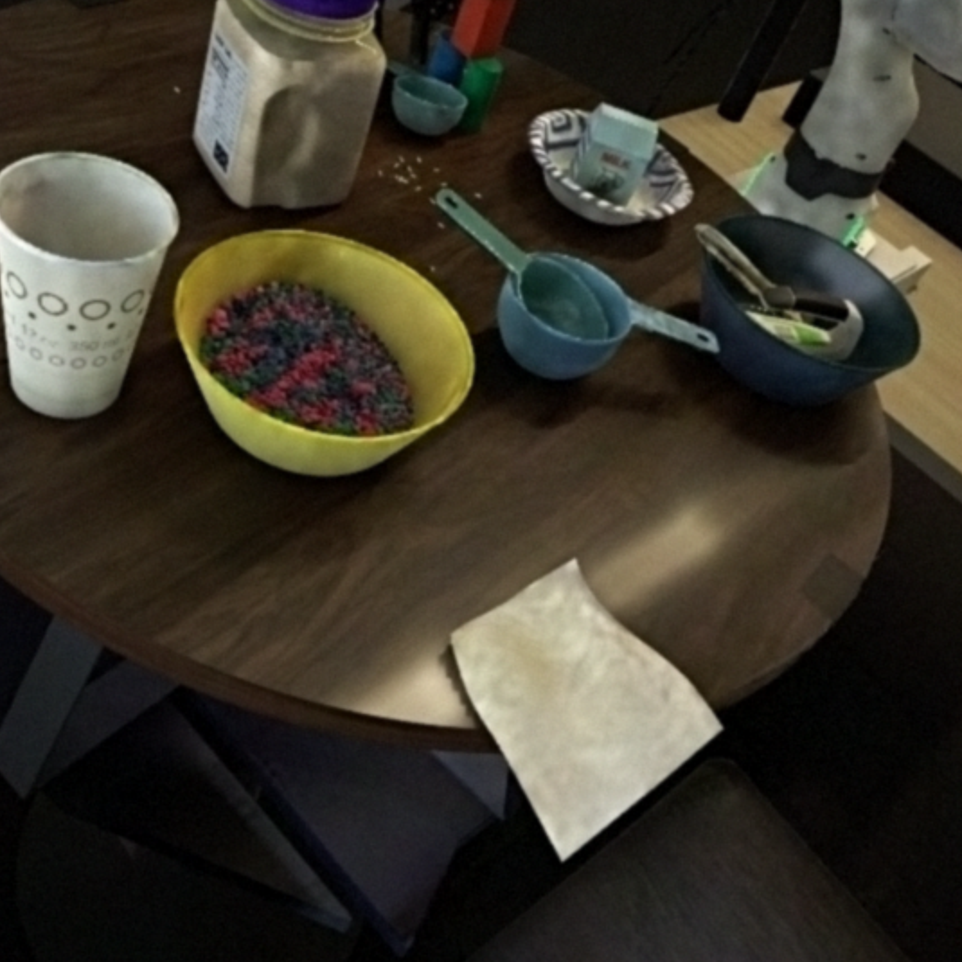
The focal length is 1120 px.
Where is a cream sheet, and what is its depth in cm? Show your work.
Location: (592, 675)
Endpoints: (501, 605), (643, 794)
Apparent size = sqrt((643 - 501)**2 + (794 - 605)**2) = 236 px
Real size ~ 12.0 cm
Distance = focal length * real size / apparent size = 1120 * 12.0 / 236 = 56.9 cm
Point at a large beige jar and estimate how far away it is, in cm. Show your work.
Location: (306, 139)
Endpoints: (201, 84), (372, 116)
Apparent size = sqrt((372 - 201)**2 + (116 - 84)**2) = 174 px
Real size ~ 12.4 cm
Distance = focal length * real size / apparent size = 1120 * 12.4 / 174 = 79.8 cm
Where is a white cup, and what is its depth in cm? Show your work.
Location: (114, 250)
Endpoints: (75, 153), (108, 406)
Apparent size = sqrt((108 - 75)**2 + (406 - 153)**2) = 255 px
Real size ~ 13.8 cm
Distance = focal length * real size / apparent size = 1120 * 13.8 / 255 = 60.6 cm
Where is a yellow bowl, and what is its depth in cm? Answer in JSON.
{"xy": [290, 254], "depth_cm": 69.4}
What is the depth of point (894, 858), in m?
1.90
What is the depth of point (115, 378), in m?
0.61
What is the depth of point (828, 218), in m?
1.35
